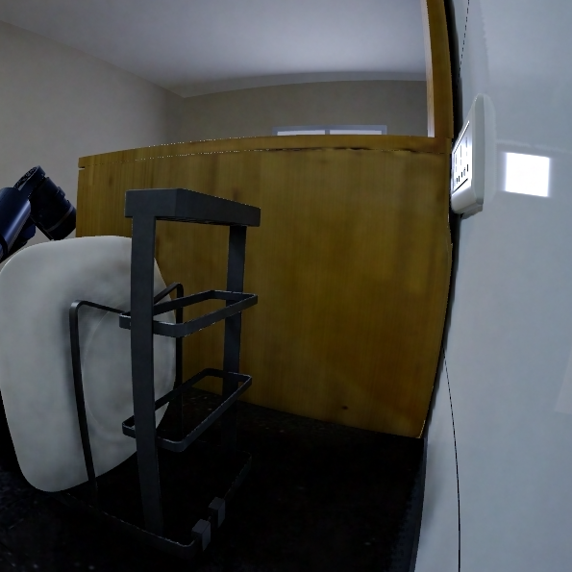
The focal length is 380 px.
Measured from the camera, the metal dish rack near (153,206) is 17 centimetres away.
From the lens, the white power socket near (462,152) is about 26 centimetres away.
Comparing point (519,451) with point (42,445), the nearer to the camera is point (519,451).
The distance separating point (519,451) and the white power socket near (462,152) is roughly 24 centimetres.
